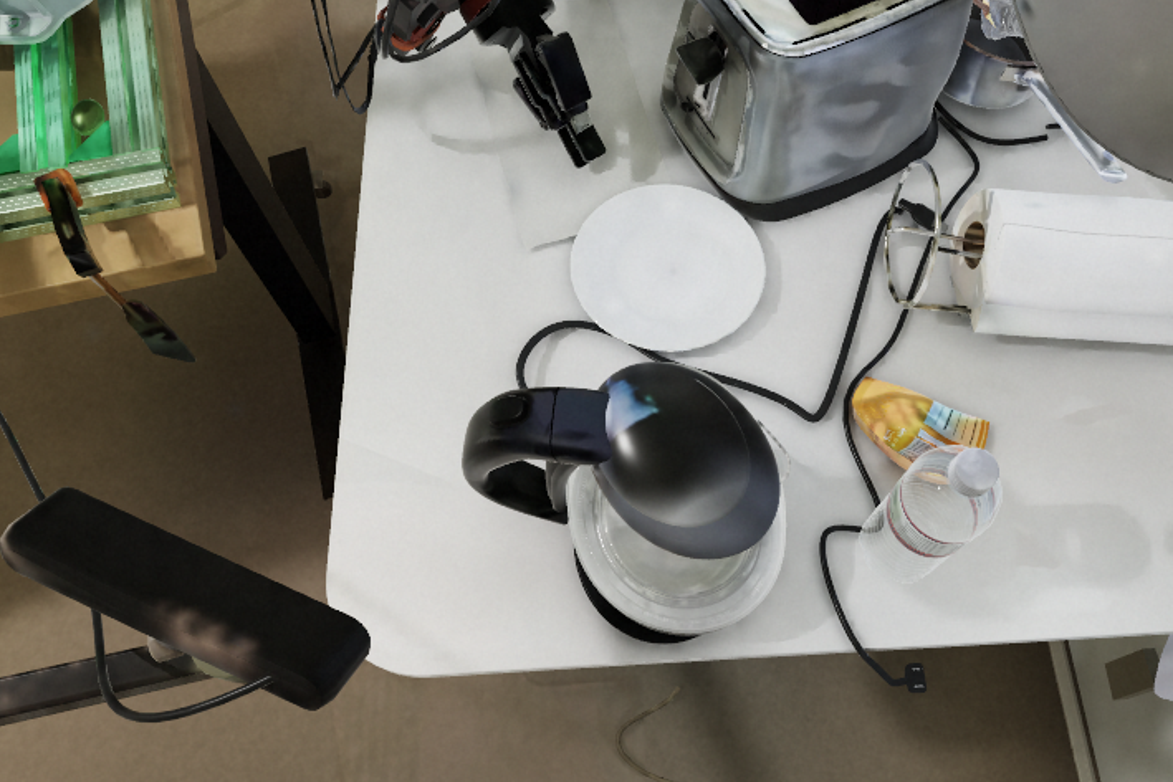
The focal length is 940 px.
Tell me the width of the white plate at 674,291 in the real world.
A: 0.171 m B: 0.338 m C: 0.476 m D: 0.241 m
A
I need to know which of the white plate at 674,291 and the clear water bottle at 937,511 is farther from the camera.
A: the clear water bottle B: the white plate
B
